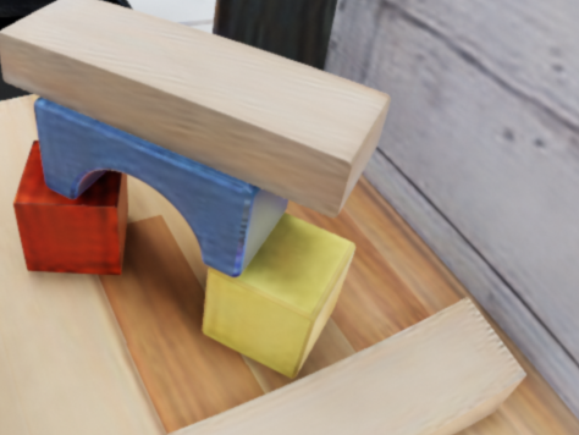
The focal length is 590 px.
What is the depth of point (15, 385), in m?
0.14
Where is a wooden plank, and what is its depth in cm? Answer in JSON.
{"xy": [448, 395], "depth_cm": 13.3}
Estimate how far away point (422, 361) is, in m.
0.14
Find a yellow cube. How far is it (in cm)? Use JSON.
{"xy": [301, 295], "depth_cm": 13.8}
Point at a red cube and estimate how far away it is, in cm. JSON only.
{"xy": [66, 222], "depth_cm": 15.7}
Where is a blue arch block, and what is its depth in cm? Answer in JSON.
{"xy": [216, 197], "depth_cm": 12.5}
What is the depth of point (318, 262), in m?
0.15
